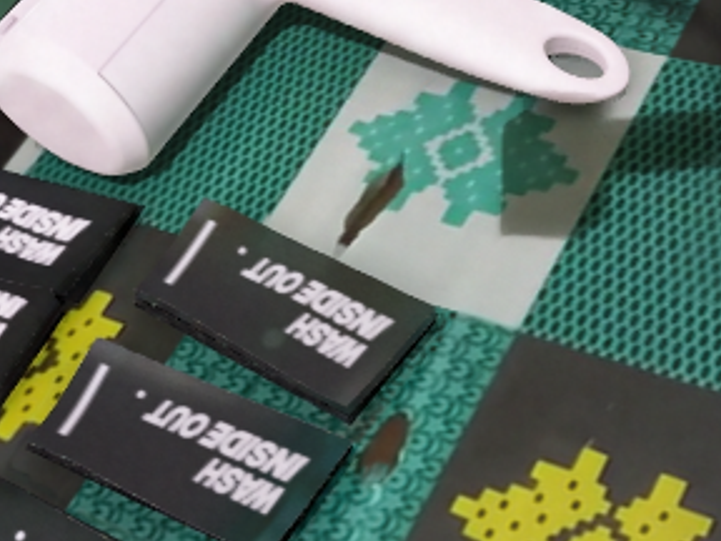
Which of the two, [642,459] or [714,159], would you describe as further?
[714,159]

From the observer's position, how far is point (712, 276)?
0.446 m

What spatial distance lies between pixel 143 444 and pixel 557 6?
0.208 metres

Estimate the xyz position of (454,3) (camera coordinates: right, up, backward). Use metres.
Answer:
(0.030, 0.085, -0.509)

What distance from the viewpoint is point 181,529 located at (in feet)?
1.418

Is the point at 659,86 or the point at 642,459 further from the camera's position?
the point at 659,86

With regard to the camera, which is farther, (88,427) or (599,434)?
(88,427)

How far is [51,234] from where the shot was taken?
50.2cm

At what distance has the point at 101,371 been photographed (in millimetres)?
463

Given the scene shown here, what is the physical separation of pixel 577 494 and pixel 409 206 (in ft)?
0.388

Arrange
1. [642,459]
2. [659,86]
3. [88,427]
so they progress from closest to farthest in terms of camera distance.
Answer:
[642,459] < [88,427] < [659,86]

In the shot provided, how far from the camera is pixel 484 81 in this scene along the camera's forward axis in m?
0.518

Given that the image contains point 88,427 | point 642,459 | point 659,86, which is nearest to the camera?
point 642,459

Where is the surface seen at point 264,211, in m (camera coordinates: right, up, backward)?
(-0.031, 0.019, -0.503)

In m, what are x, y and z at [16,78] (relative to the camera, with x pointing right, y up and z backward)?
(-0.109, 0.060, -0.501)

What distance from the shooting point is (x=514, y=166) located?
49.1 cm

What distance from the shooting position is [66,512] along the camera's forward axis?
17.52 inches

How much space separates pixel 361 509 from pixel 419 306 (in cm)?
6.3

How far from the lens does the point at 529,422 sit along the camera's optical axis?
42.9 centimetres

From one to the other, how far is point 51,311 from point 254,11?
12.5 cm

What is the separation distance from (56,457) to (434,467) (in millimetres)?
110

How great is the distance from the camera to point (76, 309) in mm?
494

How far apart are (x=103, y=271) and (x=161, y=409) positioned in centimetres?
7.0
